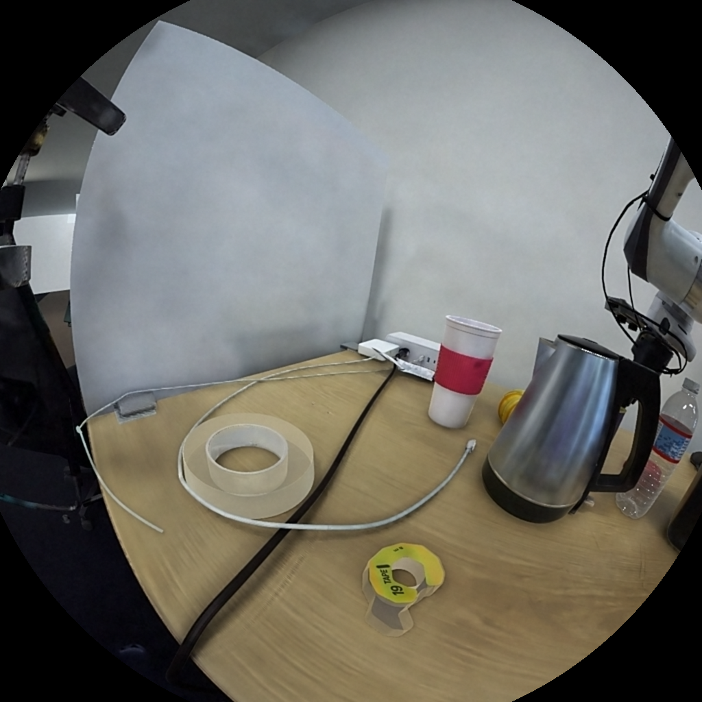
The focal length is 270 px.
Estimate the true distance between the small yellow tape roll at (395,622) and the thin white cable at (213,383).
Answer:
39.0 centimeters
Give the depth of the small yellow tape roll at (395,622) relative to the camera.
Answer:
9.8 centimeters
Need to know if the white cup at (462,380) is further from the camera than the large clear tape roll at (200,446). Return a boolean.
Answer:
true
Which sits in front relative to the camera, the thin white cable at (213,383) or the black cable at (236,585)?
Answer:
the black cable
